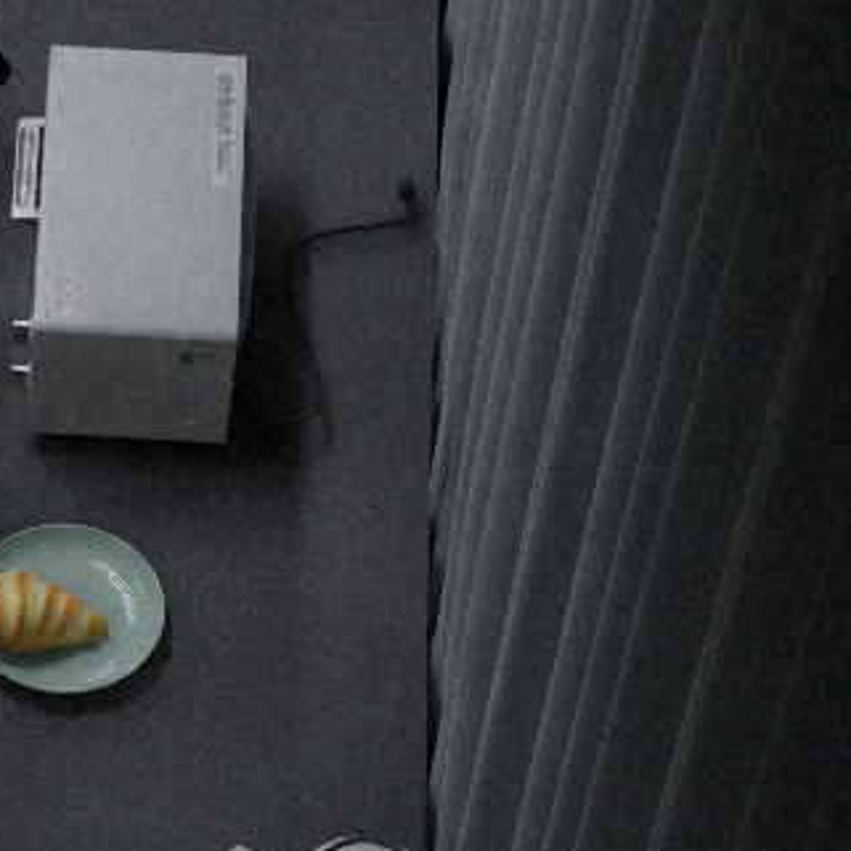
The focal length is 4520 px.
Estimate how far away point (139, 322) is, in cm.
435.4
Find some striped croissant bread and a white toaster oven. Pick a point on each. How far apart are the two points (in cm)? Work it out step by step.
Striped croissant bread: pixel (49, 611), depth ≈ 435.0 cm
White toaster oven: pixel (163, 139), depth ≈ 447.7 cm
Difference across the image ≈ 48.2 cm
Depth difference = 447.7 - 435.0 = 12.7 cm
Distance = sqrt(difference across the image^2 + depth difference^2) = sqrt(48.2^2 + 12.7^2) = 49.8 cm
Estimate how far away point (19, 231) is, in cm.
466.9
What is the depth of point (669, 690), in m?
2.750
